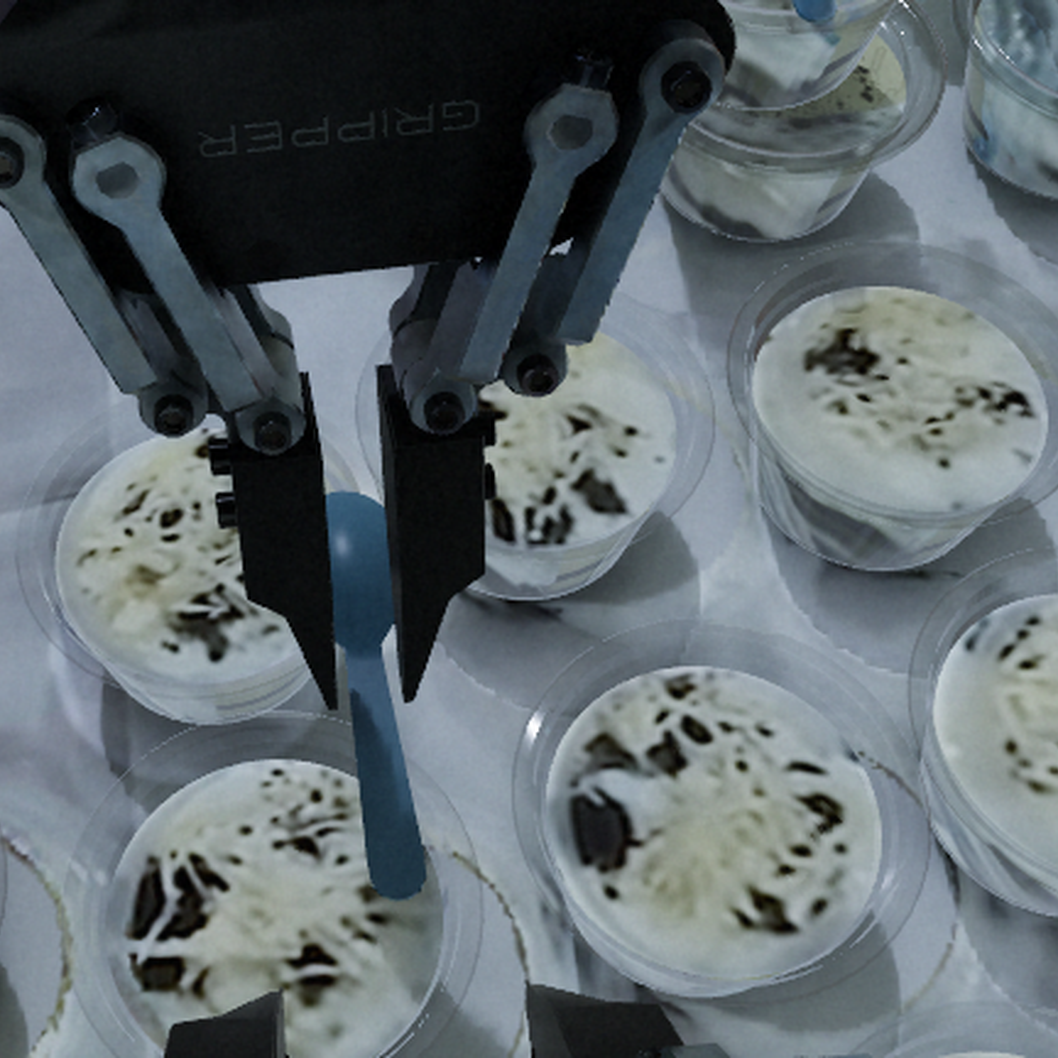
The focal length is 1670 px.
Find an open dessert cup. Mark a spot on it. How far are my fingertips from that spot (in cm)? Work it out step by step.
Where the fingertips would meet: at (401, 1005), depth ≈ 23.0 cm
Open dessert cup: at (843, 429), depth ≈ 37.0 cm
Forward = object depth - fingertip depth = 37.0 - 23.0 = 14.0 cm
Right of the fingertips ≈ 10.6 cm
Down from the fingertips ≈ -8.7 cm
Distance = √(forward² + right² + down²) = √(14.0² + 10.6² + (-8.7)²) = 19.6 cm
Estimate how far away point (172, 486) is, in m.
0.37
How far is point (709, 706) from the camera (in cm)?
33.9
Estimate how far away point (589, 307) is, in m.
0.21
